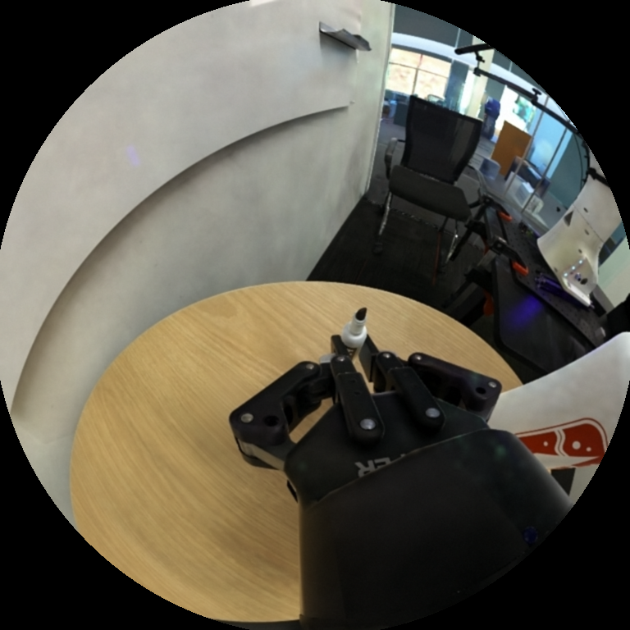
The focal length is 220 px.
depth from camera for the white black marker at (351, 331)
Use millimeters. around 139 millimeters
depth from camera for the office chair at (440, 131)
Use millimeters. around 840 millimeters
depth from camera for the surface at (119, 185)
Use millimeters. around 155 millimeters
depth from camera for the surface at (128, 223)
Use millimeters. around 213 millimeters
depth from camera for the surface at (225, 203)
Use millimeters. around 384 millimeters
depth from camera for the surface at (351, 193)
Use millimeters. around 1261 millimeters
